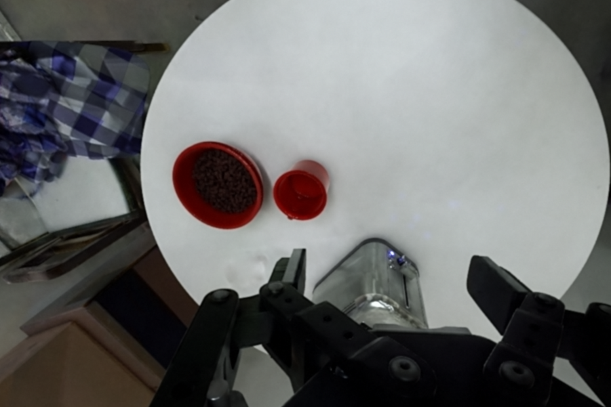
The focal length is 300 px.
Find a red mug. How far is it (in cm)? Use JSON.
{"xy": [300, 186], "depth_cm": 57.7}
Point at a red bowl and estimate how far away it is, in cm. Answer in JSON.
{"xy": [188, 196], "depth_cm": 56.2}
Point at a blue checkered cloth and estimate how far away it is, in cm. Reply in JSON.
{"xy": [15, 137], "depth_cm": 79.2}
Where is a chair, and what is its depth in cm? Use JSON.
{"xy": [67, 196], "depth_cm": 90.0}
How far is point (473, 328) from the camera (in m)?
0.698
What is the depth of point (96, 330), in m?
0.867
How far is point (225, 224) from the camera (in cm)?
56.9
